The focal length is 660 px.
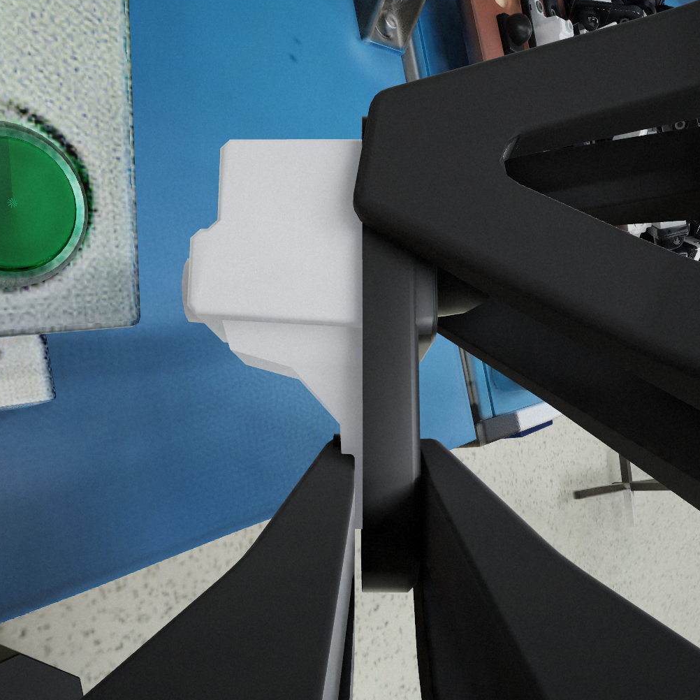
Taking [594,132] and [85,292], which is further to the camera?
[85,292]

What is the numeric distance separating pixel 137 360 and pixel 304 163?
199 millimetres

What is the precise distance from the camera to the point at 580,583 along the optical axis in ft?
0.145

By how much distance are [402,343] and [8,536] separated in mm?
197

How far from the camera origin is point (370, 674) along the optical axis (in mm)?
1529

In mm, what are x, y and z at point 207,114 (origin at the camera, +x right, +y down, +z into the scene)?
(-65, -107, 300)

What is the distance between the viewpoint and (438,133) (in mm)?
69

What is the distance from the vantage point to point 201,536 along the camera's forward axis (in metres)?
0.265

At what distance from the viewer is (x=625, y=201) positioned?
9.7cm

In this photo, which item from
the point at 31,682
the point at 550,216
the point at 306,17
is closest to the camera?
the point at 550,216

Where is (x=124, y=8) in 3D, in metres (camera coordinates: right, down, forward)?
(-0.044, -0.066, 0.128)

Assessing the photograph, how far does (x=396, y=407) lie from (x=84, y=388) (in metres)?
0.200

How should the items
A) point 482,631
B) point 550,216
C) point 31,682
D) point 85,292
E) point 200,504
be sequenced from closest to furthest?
point 482,631
point 550,216
point 85,292
point 200,504
point 31,682

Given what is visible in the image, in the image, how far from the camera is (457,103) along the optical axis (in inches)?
2.74

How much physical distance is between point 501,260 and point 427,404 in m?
0.320

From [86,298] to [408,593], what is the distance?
5.462ft

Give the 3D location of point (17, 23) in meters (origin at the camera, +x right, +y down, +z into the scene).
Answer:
(-0.058, -0.057, 0.115)

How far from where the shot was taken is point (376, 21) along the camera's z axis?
1.262 feet

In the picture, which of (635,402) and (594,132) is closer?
(594,132)

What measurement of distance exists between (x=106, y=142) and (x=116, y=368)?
13.7 cm

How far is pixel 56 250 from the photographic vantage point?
12.1 cm

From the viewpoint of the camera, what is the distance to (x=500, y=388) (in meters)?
0.433

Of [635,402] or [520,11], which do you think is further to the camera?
[520,11]
